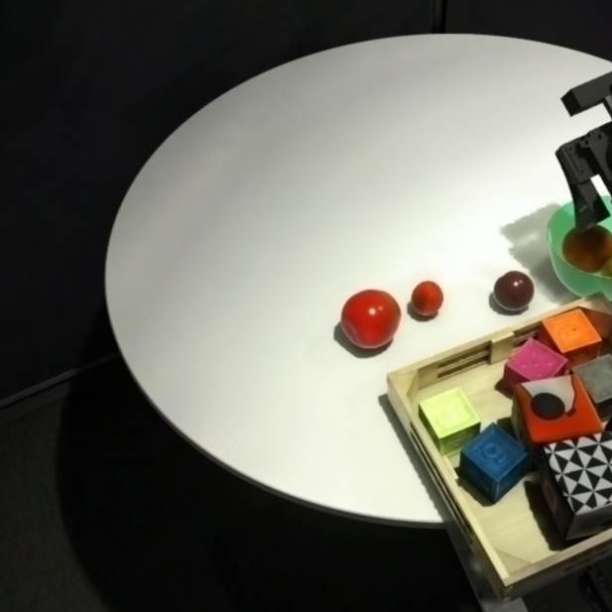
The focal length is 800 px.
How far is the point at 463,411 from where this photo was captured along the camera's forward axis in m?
0.911

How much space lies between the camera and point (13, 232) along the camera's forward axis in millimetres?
1644

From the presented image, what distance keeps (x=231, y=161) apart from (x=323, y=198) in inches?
7.51

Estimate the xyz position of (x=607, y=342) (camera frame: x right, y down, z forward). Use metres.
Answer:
(0.385, 0.047, 1.008)

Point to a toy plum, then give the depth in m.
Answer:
(512, 292), 1.032 m

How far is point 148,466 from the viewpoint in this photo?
1.833 m

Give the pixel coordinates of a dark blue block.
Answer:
[481, 465]

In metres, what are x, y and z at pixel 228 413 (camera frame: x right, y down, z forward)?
(-0.097, 0.135, 1.013)

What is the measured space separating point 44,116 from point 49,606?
0.974 metres

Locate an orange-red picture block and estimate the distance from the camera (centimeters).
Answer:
[542,421], 85.4 centimeters

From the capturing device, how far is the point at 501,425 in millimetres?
950

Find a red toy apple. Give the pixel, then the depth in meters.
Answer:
(364,309), 1.003 meters

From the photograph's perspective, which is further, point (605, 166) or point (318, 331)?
point (318, 331)

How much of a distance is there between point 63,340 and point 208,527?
1.855 ft

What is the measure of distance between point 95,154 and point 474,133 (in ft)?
2.488

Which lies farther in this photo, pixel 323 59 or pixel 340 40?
pixel 340 40

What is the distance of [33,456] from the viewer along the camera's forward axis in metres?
1.888

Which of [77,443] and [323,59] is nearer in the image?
[323,59]

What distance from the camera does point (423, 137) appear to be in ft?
4.347

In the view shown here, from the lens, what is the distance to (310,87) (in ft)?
4.767

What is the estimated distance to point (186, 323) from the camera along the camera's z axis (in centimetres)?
111.8
